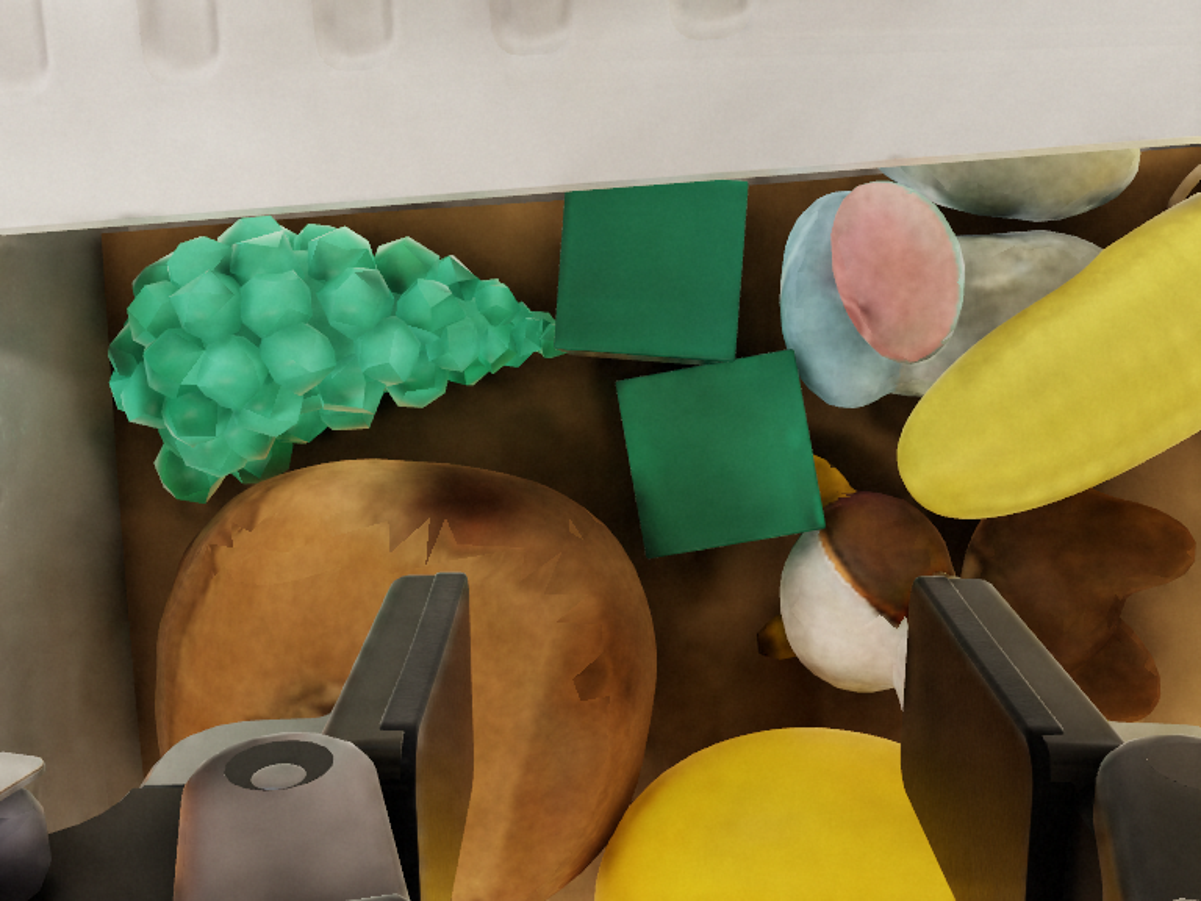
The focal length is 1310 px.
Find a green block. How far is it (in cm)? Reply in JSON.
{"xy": [729, 430], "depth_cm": 21.0}
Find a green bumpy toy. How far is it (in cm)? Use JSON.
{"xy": [313, 355], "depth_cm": 20.5}
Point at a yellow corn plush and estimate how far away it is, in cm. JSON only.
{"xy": [1107, 396], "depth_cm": 19.2}
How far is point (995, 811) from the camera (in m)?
0.10
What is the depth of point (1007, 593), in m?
0.21
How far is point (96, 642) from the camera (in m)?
0.23
